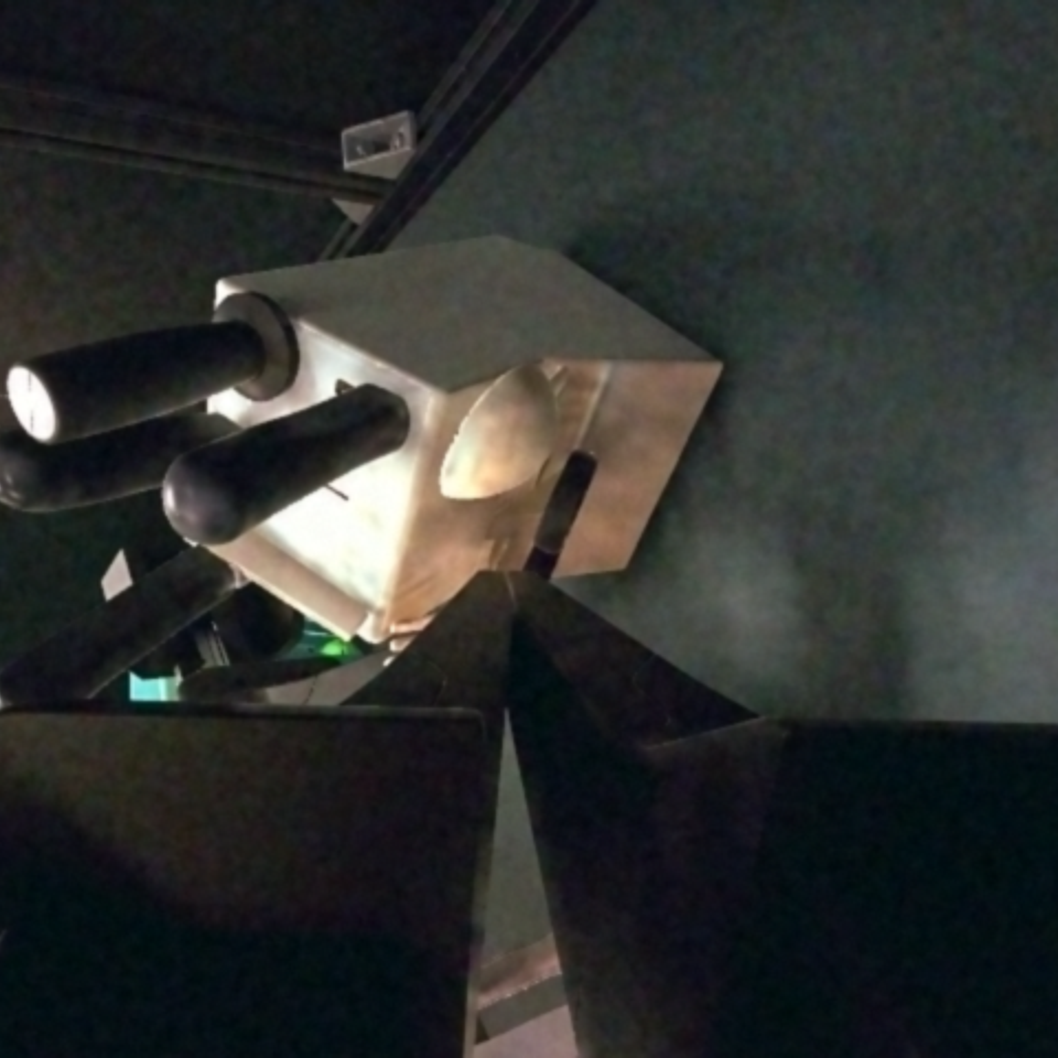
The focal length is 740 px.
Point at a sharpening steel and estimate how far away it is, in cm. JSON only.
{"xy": [263, 349], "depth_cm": 15.7}
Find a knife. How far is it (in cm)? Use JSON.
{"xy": [221, 501], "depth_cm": 10.9}
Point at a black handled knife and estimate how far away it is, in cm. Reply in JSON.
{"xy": [131, 631], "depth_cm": 16.1}
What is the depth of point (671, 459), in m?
0.217
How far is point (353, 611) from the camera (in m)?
0.177
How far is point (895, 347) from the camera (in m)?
0.165
